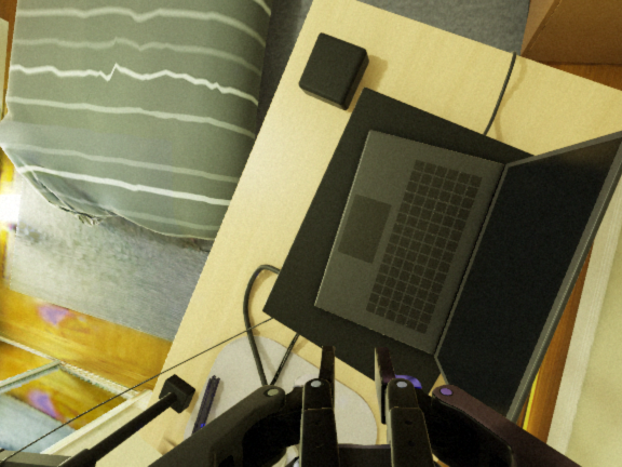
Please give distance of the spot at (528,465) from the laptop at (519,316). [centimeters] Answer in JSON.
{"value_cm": 25.3}
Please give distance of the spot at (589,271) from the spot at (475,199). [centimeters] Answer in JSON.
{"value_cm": 120.3}
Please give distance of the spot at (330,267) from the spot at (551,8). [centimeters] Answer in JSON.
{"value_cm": 119.2}
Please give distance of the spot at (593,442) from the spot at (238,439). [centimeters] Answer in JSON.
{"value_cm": 154.6}
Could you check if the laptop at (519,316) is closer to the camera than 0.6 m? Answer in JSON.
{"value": true}
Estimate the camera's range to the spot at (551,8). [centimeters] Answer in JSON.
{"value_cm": 89.5}
